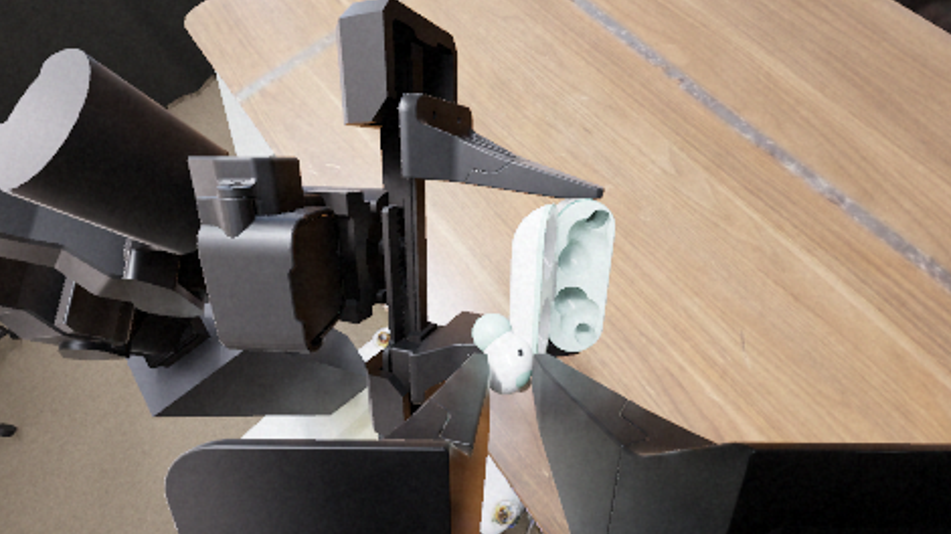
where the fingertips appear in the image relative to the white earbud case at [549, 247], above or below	Below.
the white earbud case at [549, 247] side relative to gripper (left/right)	Right.
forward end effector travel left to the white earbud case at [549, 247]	1.8 in.
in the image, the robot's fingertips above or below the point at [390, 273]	Below.
